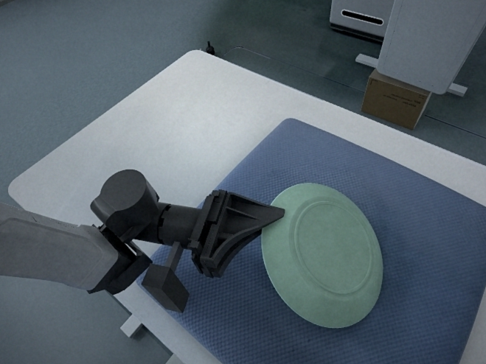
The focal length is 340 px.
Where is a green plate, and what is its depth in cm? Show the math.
Position in the image: (340, 252)
Endpoints: (288, 187), (355, 323)
Size in pixels = √((355 − 288)² + (323 − 187)²) = 152 px
Actual size ≈ 19.8 cm
Depth = focal length × actual size ÷ size in pixels = 340 × 19.8 ÷ 152 = 44.3 cm
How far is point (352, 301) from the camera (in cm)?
43.2
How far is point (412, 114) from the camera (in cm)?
181.1
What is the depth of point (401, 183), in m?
0.587
